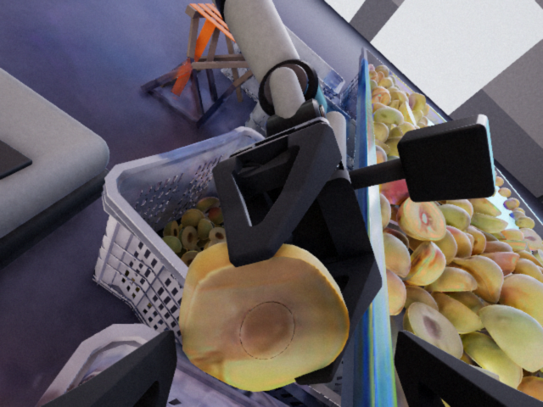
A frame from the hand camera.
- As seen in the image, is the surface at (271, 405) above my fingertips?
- No.
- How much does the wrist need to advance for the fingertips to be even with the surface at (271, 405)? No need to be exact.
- 14cm or so.
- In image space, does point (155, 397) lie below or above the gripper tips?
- Point (155, 397) appears below the gripper tips in the image.
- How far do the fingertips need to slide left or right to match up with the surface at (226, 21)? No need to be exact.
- About 6cm to the left, I think.
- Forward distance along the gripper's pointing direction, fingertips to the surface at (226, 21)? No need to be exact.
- Estimated 29cm.
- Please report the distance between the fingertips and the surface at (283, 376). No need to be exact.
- Around 2cm to the surface at (283, 376).
